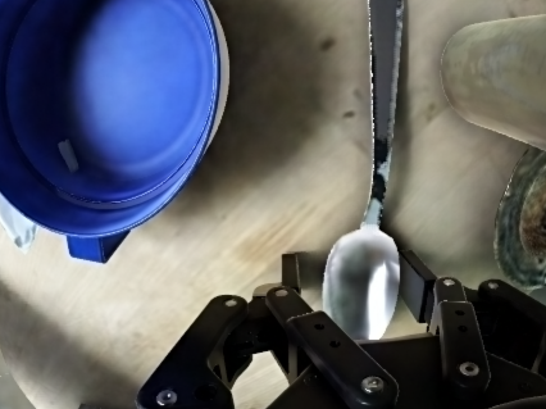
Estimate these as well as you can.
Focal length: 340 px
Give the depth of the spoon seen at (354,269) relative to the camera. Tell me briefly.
16.1 centimetres or so.
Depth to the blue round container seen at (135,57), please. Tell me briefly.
It's about 12.3 centimetres away.
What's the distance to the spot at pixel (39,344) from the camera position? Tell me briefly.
It's roughly 20.0 centimetres from the lens.
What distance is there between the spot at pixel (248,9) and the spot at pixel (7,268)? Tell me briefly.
About 21.4 centimetres apart.
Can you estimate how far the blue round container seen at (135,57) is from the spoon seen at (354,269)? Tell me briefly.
That's roughly 14.2 centimetres.
